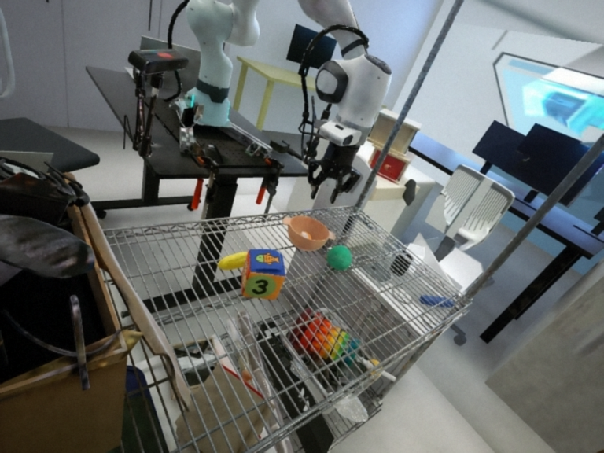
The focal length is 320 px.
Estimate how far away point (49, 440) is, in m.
0.315
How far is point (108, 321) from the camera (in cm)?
33.9
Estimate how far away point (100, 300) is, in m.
0.365
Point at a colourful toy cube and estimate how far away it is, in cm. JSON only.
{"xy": [257, 283], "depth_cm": 65.8}
